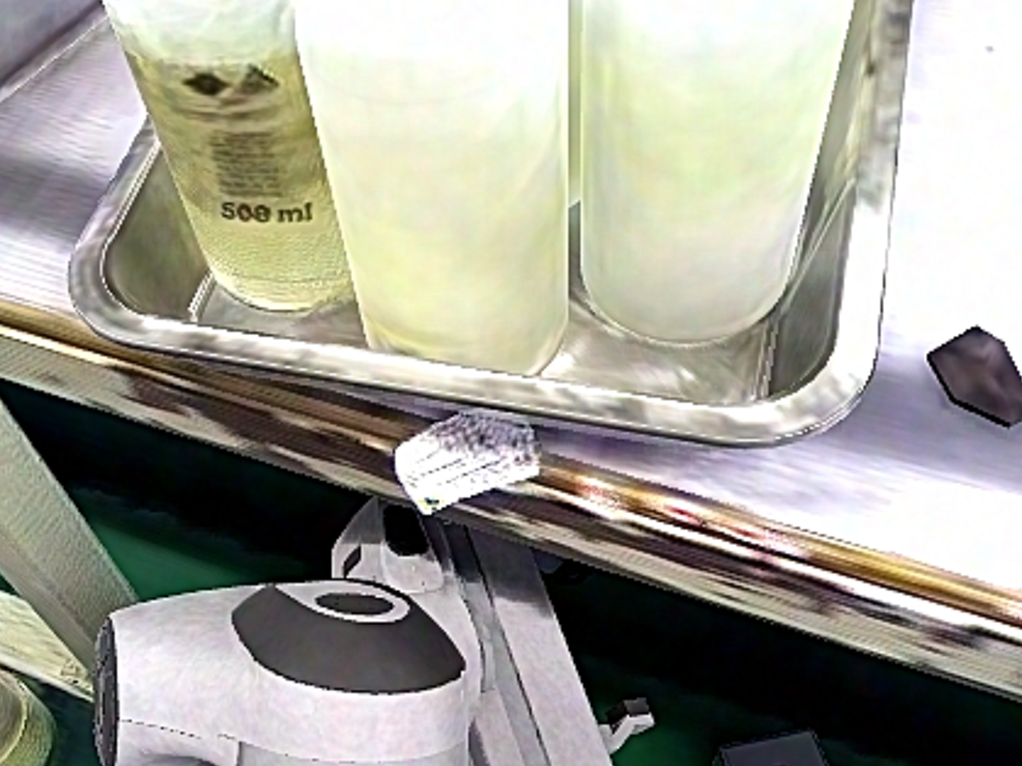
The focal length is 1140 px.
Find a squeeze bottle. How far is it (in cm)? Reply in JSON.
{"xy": [393, 84], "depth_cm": 28.2}
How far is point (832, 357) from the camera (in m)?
0.330
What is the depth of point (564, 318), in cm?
39.1
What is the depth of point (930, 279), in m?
0.399
